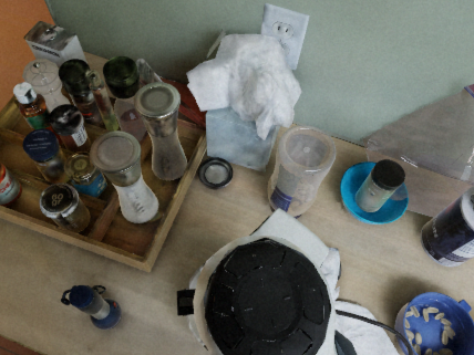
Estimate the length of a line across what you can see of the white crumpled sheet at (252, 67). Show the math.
Real span: about 12.3 cm
Edge pixels: (234, 109), (267, 36)
Span in pixels = sqrt((267 - 234)^2 + (109 - 36)^2) = 80 px
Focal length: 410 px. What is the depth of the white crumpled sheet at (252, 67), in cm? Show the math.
Depth = focal length * real span / span in pixels = 410 * 12.3 / 80 = 63.0 cm
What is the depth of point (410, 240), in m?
0.711
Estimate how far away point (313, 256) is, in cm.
37.7
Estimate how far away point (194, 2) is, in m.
0.663
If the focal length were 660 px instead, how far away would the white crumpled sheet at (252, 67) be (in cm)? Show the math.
Depth = focal length * real span / span in pixels = 660 * 12.3 / 80 = 101.5 cm
